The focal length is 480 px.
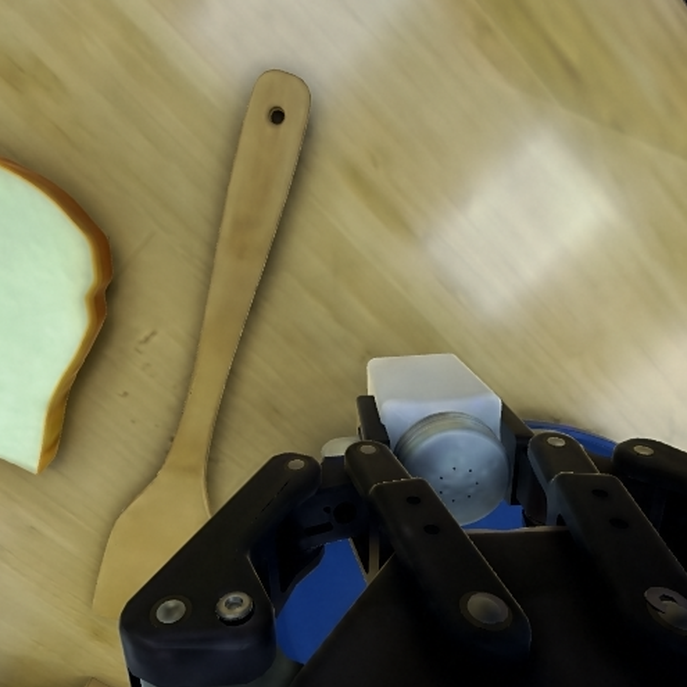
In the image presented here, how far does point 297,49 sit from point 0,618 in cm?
35.2

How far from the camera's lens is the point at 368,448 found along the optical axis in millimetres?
121

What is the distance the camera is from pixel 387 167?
21.2 centimetres

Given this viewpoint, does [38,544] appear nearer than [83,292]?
No

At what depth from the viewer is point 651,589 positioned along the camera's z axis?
0.233 ft

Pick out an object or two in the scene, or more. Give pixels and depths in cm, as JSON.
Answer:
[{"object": "wooden spatula", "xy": [157, 529], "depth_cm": 25.3}, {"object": "white salt shaker", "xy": [400, 401], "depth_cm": 14.0}]

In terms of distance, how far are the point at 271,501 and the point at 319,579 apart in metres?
0.199

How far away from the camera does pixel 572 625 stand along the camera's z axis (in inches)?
2.85

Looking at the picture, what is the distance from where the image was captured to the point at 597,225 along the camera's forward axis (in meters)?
0.223

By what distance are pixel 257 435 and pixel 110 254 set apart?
0.112 m

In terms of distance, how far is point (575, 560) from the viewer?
0.282ft

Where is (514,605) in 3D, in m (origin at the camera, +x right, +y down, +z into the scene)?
(0.024, 0.037, 0.068)

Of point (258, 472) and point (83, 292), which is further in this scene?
point (83, 292)

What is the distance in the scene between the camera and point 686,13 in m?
0.201

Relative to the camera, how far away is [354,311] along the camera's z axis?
9.05 inches

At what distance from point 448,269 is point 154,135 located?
0.142 metres

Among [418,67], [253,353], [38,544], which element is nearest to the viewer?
[418,67]

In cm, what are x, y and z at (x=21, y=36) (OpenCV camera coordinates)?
(-13.0, -12.4, 19.1)
